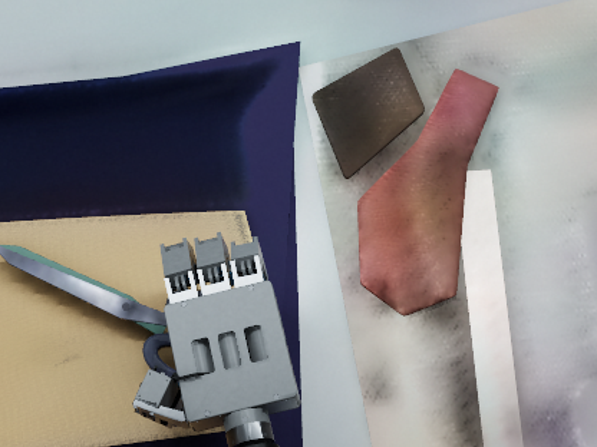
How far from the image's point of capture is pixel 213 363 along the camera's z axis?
1.365m

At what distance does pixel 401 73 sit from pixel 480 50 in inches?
3.68

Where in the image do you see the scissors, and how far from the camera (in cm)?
(122,307), 151.6 cm

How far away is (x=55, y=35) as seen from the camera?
1653 millimetres

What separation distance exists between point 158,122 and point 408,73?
0.273 meters

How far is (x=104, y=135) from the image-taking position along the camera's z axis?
1616mm

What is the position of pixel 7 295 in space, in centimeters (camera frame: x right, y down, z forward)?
(-29.7, 7.4, 154.9)

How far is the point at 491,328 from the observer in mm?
1569

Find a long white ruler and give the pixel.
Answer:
(495,357)

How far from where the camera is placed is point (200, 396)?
1.341 meters

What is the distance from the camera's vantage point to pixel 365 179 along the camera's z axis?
5.304 ft

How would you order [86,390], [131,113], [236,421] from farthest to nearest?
[131,113]
[86,390]
[236,421]

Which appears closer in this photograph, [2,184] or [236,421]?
[236,421]

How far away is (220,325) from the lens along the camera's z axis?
1364 millimetres

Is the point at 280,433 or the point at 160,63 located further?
the point at 160,63

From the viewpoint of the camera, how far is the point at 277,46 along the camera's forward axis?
1.650m

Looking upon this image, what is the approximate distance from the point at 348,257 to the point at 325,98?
0.178m

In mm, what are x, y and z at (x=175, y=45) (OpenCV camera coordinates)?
(-133, -193, 1657)

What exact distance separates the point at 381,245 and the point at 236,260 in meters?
0.227
